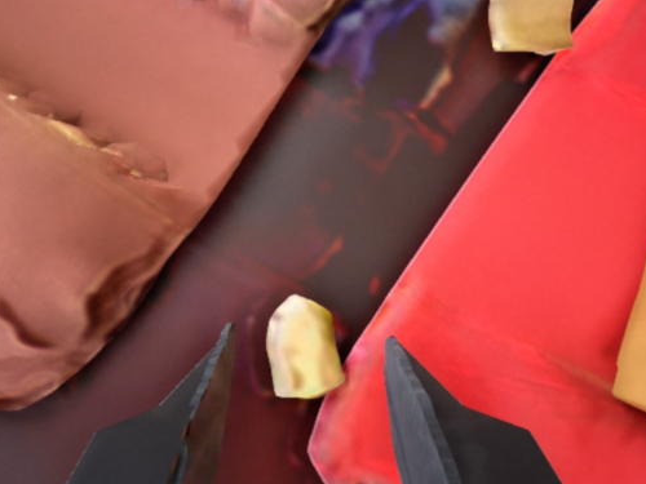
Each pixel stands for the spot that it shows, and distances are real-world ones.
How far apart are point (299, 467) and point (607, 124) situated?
4.04 inches

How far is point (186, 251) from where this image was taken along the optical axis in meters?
0.10

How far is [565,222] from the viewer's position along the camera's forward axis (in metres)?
0.10

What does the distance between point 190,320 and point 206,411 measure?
1.46 inches

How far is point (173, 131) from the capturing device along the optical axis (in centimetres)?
10.1

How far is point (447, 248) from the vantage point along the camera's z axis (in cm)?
10.1

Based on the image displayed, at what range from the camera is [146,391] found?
10.0 cm

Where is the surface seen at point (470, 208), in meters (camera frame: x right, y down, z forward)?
(0.032, -0.007, 0.102)

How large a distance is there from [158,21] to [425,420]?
10.2 cm

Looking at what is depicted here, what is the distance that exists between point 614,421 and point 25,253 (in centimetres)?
12.2

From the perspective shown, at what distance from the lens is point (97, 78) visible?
0.10 meters

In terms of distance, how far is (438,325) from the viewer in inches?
3.87

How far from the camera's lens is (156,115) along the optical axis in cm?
10.2

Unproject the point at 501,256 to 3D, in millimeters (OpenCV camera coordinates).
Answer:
(38, 3, 101)
